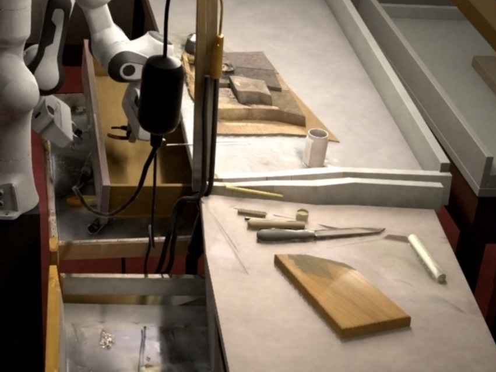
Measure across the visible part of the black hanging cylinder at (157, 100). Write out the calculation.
True size ≈ 8.5 cm
Edge pixels: (139, 99), (181, 103)
Apparent size = √((181 - 139)² + (103 - 99)²) = 42 px
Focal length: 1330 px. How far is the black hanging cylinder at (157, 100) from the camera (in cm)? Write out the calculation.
Depth = focal length × true size / apparent size = 1330 × 8.5 / 42 = 269.2 cm
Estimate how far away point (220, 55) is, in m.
2.90
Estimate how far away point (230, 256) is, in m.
2.86
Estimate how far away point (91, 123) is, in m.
3.52
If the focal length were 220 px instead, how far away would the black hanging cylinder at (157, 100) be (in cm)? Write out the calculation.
Depth = focal length × true size / apparent size = 220 × 8.5 / 42 = 44.5 cm
